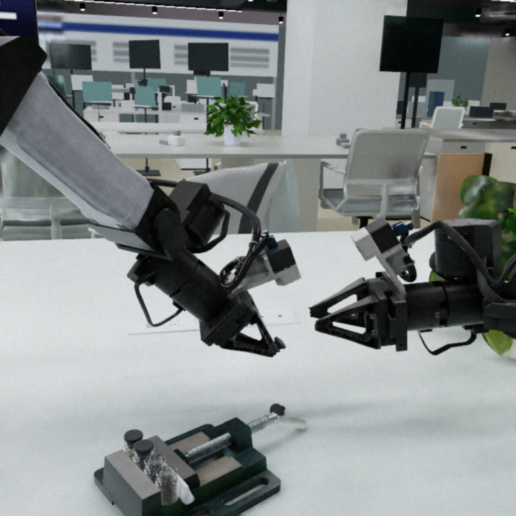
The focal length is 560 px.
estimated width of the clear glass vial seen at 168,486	2.1cm
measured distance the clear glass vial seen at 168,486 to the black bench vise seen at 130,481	3.8cm
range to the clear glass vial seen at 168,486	52.0cm
